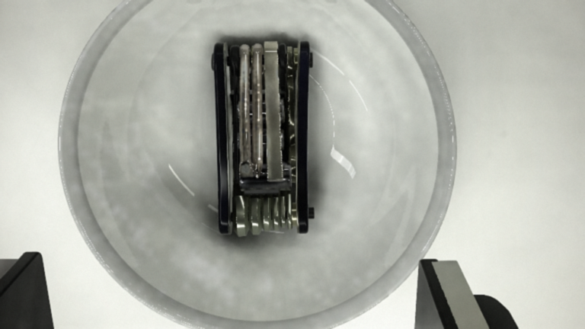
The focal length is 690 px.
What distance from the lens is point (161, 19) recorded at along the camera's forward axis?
285mm

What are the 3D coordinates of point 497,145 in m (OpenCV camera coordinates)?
(0.102, -0.010, 0.344)

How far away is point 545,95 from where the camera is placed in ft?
1.112

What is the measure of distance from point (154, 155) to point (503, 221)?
0.178 metres

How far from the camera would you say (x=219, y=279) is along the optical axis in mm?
309

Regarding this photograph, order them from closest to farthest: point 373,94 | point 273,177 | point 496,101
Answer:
point 273,177 < point 373,94 < point 496,101

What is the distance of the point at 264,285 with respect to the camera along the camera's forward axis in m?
0.310

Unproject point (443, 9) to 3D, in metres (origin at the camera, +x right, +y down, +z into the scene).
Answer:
(0.072, -0.074, 0.331)

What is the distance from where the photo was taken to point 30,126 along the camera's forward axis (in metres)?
0.343

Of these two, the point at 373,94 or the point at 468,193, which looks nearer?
the point at 373,94

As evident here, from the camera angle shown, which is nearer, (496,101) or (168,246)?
(168,246)

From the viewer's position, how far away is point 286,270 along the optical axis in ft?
1.042

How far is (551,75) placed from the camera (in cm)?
33.7

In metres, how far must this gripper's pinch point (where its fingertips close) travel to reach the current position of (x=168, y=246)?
0.181

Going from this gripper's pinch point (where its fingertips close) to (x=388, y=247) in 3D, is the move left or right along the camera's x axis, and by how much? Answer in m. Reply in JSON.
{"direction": "right", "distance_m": 0.051}

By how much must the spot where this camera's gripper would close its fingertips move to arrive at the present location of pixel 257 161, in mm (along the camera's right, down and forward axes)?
(-4, -24, 161)

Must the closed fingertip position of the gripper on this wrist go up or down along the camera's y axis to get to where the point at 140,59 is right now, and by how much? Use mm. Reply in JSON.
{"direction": "up", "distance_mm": 68}

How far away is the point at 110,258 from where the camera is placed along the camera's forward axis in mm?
274

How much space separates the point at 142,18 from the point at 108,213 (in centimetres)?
8.1

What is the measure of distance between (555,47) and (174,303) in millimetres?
215

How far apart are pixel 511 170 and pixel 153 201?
17.7 cm

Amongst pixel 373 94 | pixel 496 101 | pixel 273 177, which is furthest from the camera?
pixel 496 101

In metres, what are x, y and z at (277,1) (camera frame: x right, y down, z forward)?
(-0.006, -0.071, 0.302)

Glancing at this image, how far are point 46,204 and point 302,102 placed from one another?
14.5 centimetres

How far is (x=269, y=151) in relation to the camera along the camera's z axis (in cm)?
29.8

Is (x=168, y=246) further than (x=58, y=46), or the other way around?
(x=58, y=46)

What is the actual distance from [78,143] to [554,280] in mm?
246
